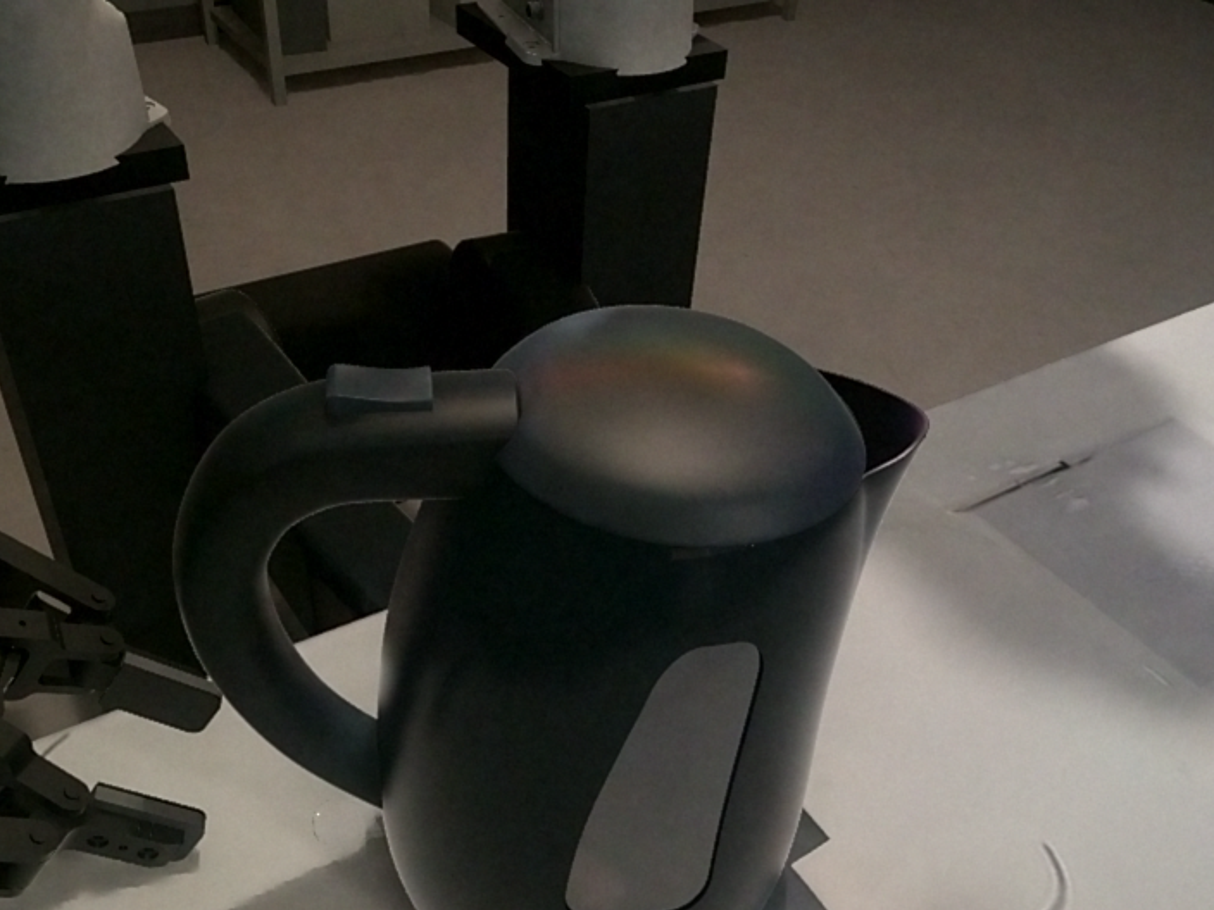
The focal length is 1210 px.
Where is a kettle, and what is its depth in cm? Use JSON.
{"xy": [628, 524], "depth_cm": 31.3}
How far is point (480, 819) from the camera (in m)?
0.370
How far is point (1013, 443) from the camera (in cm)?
69.9
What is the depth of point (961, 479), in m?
0.670
